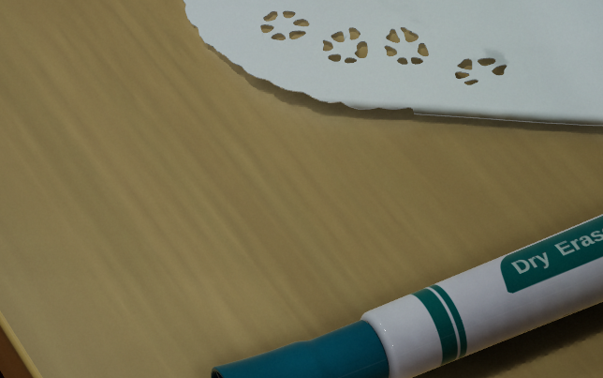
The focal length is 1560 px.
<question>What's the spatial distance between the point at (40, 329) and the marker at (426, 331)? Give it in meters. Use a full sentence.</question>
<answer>distance from the point at (40, 329) to the marker at (426, 331) is roughly 0.086 m</answer>
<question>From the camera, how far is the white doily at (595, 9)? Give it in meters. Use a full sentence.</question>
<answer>The camera's distance to the white doily at (595, 9) comes out to 0.416 m.</answer>
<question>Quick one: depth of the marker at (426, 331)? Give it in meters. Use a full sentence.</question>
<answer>Along the camera's viewing axis, the marker at (426, 331) is 0.330 m out.</answer>
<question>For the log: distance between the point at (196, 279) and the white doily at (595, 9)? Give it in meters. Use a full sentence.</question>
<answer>distance from the point at (196, 279) to the white doily at (595, 9) is roughly 0.136 m</answer>
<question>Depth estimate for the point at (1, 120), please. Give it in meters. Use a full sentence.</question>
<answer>From the look of it, the point at (1, 120) is 0.385 m from the camera.</answer>
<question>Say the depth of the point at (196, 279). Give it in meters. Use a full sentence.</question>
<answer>From the look of it, the point at (196, 279) is 0.357 m from the camera.</answer>
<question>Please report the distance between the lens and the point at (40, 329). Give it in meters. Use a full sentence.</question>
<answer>The z-distance from the camera to the point at (40, 329) is 0.347 m.</answer>
